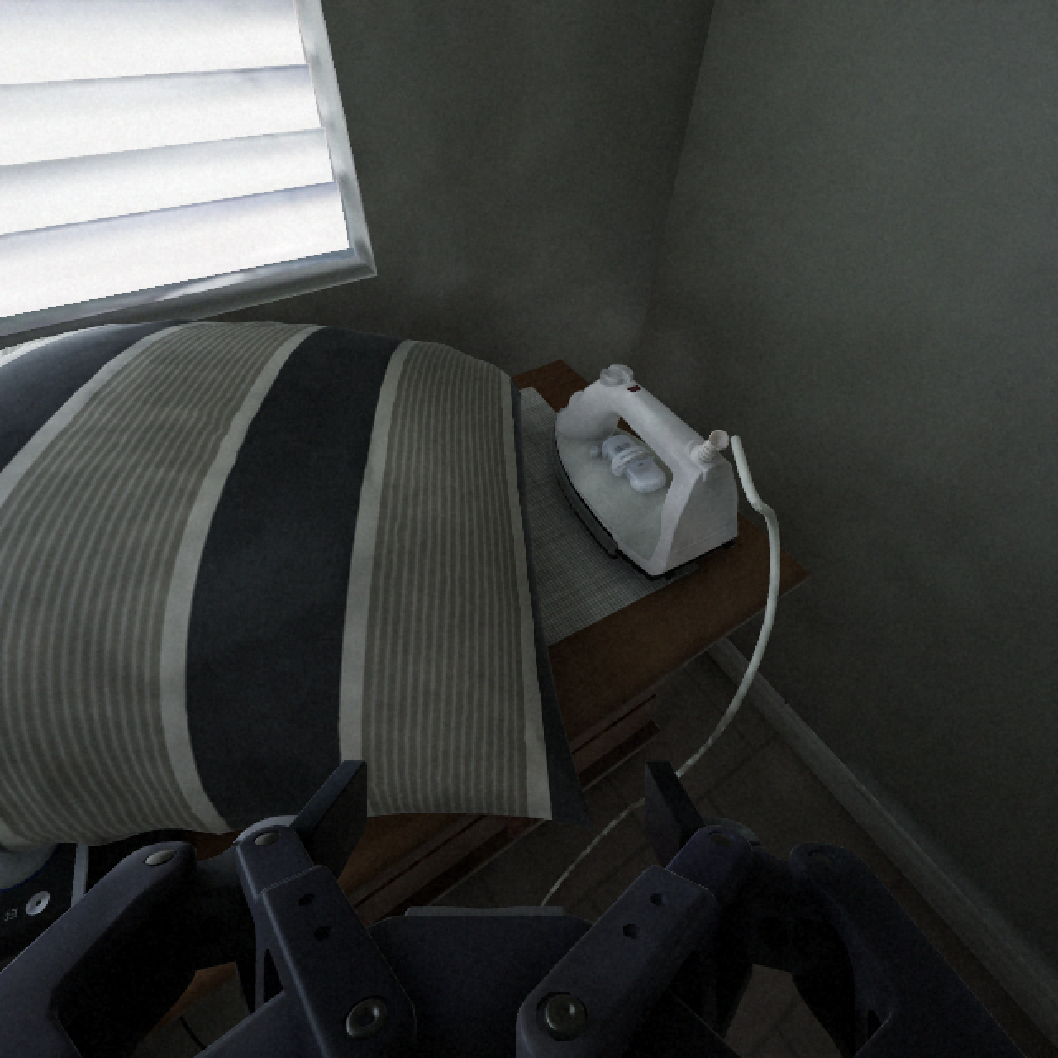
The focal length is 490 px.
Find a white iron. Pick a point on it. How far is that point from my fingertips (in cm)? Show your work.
Where the fingertips would meet: at (507, 772), depth ≈ 16.5 cm
White iron: at (624, 503), depth ≈ 46.4 cm
Ahead = object depth - fingertip depth = 46.4 - 16.5 = 29.9 cm
Right of the fingertips ≈ 9.7 cm
Down from the fingertips ≈ -10.5 cm
Straight-line distance = √(ahead² + right² + down²) = √(29.9² + 9.7² + (-10.5)²) = 33.1 cm
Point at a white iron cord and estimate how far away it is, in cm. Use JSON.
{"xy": [774, 549], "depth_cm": 33.4}
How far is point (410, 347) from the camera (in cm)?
42.7
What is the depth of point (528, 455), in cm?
57.2
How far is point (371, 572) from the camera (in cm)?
25.3
